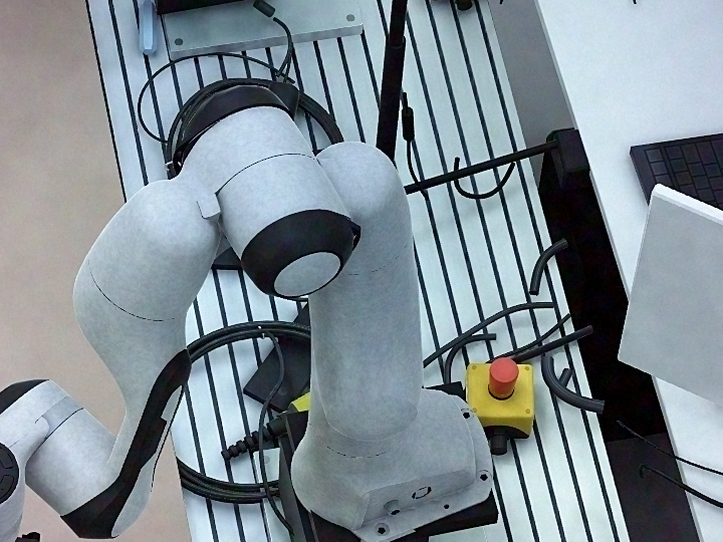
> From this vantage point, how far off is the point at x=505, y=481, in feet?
13.3
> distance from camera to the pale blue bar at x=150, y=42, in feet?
14.2
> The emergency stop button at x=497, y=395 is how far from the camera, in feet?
13.2
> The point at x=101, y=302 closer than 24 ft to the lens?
Yes
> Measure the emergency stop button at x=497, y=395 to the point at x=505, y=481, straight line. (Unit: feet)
0.3
